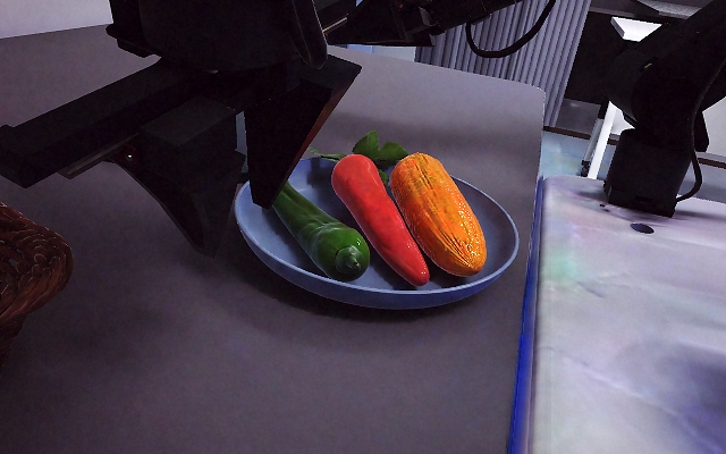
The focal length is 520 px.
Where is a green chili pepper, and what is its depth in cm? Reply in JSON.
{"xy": [309, 225], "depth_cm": 33.9}
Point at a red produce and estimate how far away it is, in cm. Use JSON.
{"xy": [380, 224], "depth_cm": 34.8}
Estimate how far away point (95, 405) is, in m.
0.23
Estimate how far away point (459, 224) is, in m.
0.33
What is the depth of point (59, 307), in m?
0.29
